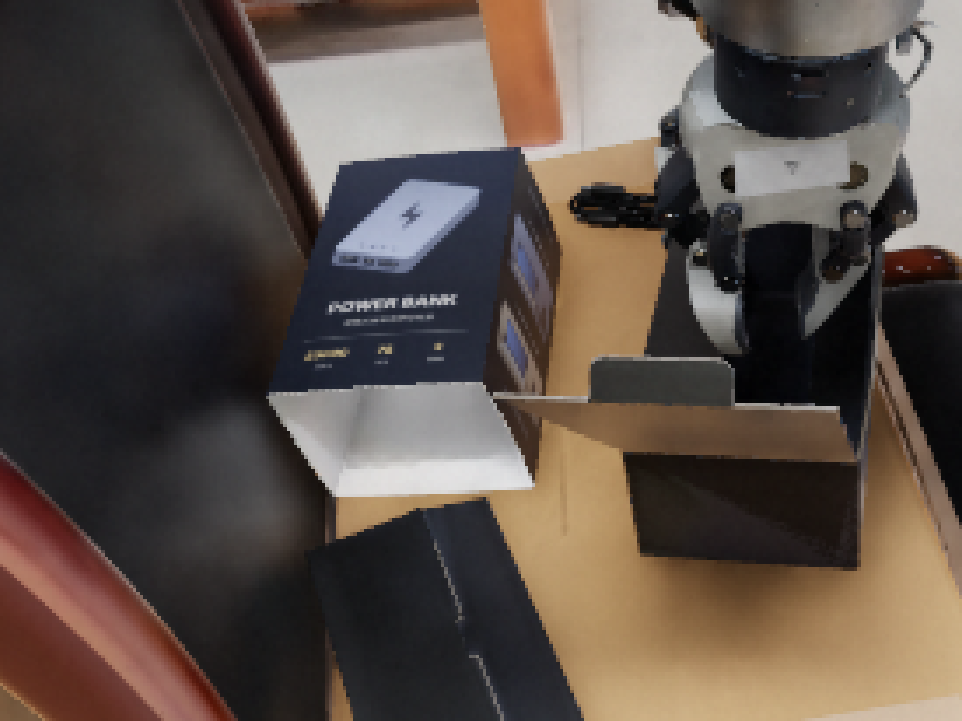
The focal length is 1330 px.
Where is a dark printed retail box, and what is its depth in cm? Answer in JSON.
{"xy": [365, 348], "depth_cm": 60.3}
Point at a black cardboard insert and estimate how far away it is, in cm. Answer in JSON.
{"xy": [404, 596], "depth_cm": 58.0}
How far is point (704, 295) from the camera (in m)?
0.507
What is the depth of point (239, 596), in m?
0.512
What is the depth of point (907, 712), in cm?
52.1
